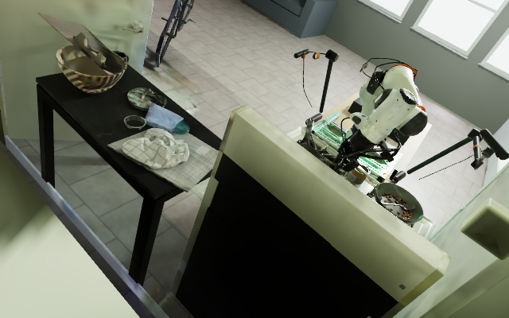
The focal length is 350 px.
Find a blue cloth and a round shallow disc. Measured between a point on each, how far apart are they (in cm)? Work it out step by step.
Blue cloth: at (158, 114), depth ≈ 169.4 cm
Round shallow disc: at (142, 95), depth ≈ 172.8 cm
Offset across the image ≈ 13.4 cm
Depth offset = 172.8 − 169.4 = 3.4 cm
Distance = √(offset across the image² + depth offset²) = √(13.4² + 3.4²) = 13.8 cm
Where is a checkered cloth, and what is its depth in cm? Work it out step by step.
Position in the image: (170, 156)
Opposite edges: (137, 138), (183, 161)
Size in the image = √((183 − 137)² + (161 − 138)²) = 51 px
Actual size ≈ 21.4 cm
Distance from the camera = focal length × actual size / size in the image = 350 × 21.4 / 51 = 146.9 cm
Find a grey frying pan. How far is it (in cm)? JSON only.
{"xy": [417, 215], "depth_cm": 142.1}
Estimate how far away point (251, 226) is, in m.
1.286
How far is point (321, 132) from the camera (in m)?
2.088
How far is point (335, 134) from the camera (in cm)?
211.3
